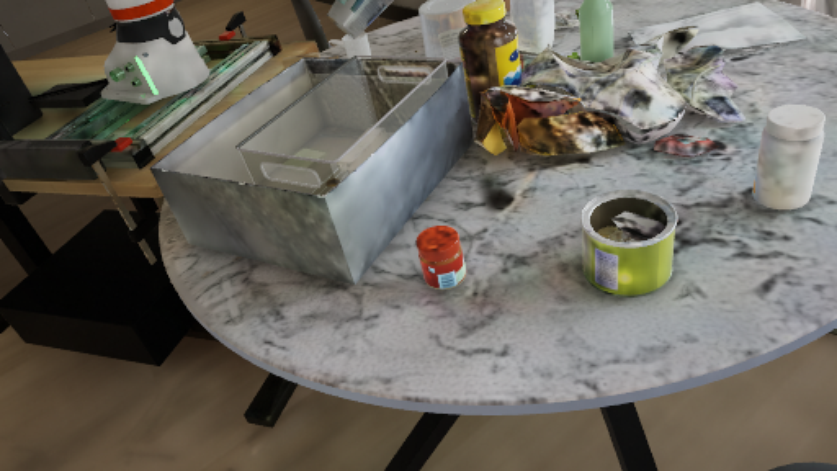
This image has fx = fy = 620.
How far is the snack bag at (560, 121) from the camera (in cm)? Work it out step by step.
Actual span ~ 16.7 cm
Opposite edges: (479, 119), (611, 123)
Span in pixels = sqrt((611 - 479)**2 + (123 - 119)**2) = 132 px
Depth = focal length * actual span / span in pixels = 620 * 16.7 / 132 = 78.4 cm
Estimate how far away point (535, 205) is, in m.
0.72
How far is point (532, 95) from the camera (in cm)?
79.0
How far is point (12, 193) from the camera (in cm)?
116.9
